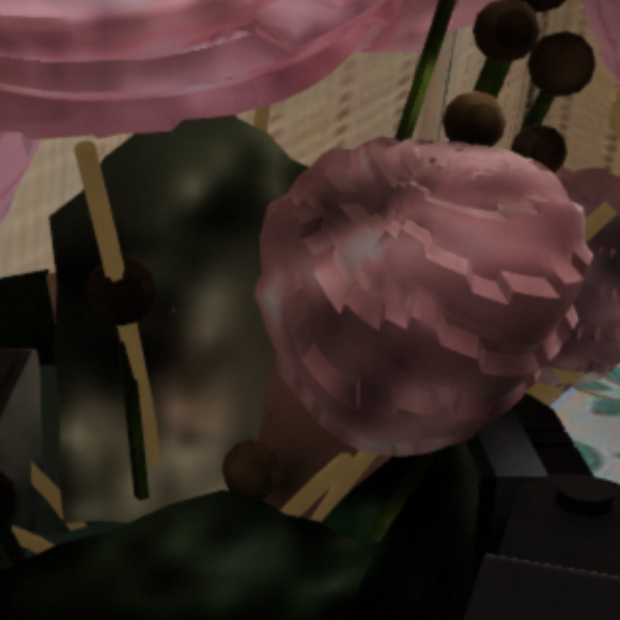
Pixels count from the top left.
Is the camera closer to point (547,464) than to point (465,167)? Return JSON.
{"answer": false}

Which is the more distant of point (239,427) and point (566,278)? Return JSON.
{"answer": "point (239,427)"}

Roughly how much farther back than point (320,16) is point (157,460), in centimetres? Return JSON.
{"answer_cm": 5.3}

